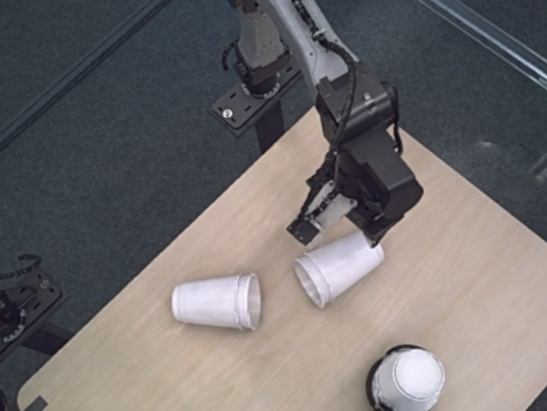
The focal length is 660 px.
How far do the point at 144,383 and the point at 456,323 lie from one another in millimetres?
514

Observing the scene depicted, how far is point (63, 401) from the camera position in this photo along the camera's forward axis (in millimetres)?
1076

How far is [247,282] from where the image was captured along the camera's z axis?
103.5 centimetres

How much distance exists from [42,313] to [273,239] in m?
0.415

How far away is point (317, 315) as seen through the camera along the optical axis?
1.092 meters

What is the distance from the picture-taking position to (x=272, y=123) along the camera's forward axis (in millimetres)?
1352

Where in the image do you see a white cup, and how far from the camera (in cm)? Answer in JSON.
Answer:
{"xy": [195, 301], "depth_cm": 104.6}

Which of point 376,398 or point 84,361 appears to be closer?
point 376,398

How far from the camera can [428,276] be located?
1.100 m

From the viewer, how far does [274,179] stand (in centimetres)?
118.2

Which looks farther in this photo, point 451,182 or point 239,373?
point 451,182

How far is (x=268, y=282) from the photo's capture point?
1118mm

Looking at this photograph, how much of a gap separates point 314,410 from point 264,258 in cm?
26.1

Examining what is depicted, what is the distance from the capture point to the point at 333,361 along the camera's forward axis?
1065mm

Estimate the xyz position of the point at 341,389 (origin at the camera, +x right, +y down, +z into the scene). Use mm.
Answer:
(107, 291, 1049)

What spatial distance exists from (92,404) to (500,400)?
2.113 feet

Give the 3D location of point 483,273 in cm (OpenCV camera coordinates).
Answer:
(34.5, 11.2, 109.4)
